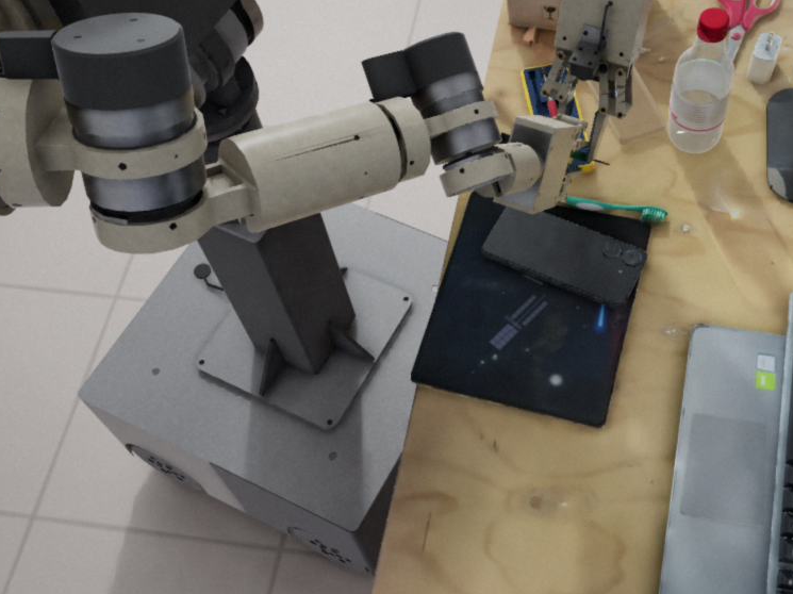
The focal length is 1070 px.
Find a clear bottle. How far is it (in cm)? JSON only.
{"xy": [705, 121], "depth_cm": 120.9}
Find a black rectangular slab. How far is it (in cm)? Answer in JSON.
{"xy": [543, 254], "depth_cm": 119.1}
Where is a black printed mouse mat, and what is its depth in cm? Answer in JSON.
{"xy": [515, 351], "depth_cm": 114.1}
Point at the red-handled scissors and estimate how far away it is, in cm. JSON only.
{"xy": [739, 9], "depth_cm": 137.2}
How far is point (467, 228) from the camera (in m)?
1.226
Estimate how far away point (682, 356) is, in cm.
113.3
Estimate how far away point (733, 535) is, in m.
1.013
